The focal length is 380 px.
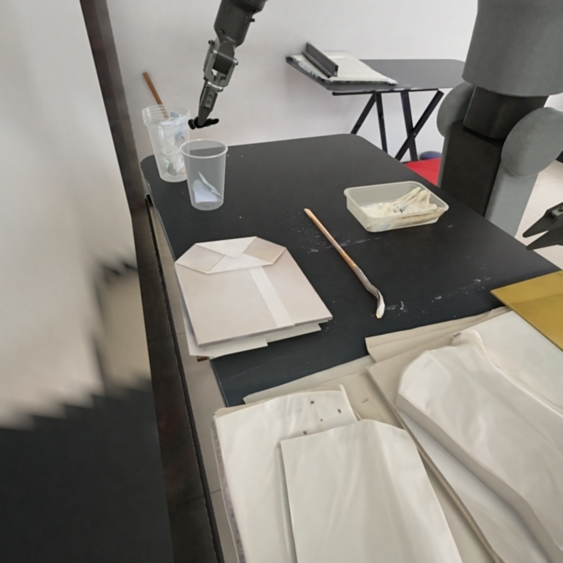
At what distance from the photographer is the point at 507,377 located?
434 mm

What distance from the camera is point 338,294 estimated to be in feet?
1.857

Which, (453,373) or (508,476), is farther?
(453,373)

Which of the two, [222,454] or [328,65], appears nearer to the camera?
[222,454]

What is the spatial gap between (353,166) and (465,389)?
65.2 cm

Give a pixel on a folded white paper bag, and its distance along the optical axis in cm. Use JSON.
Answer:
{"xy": [261, 302], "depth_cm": 50.3}

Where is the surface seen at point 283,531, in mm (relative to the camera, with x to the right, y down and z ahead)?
(1, 200, 305)

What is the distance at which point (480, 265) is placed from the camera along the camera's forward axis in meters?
0.641

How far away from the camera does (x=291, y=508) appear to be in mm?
311

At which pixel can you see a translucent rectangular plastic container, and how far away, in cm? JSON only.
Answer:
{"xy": [376, 199], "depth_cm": 78.0}

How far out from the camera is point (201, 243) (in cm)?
58.8

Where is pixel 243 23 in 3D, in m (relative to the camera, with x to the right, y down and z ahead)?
(-0.056, -0.376, 0.557)

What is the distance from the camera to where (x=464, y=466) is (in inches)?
14.29

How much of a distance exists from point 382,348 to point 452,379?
3.88 inches

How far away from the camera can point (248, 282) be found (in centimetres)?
53.1

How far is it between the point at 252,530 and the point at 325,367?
20.2cm

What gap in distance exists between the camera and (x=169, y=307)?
4.749 feet

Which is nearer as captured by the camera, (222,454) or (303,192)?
(222,454)

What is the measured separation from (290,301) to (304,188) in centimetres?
38.6
